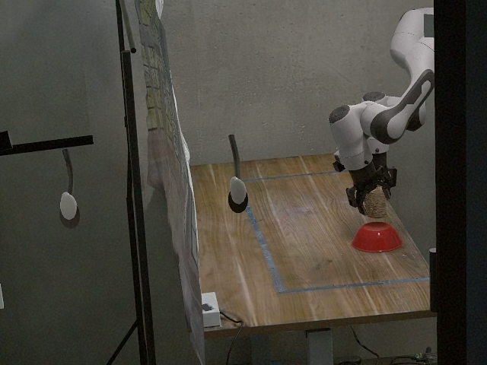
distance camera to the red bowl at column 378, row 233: 4.4 metres
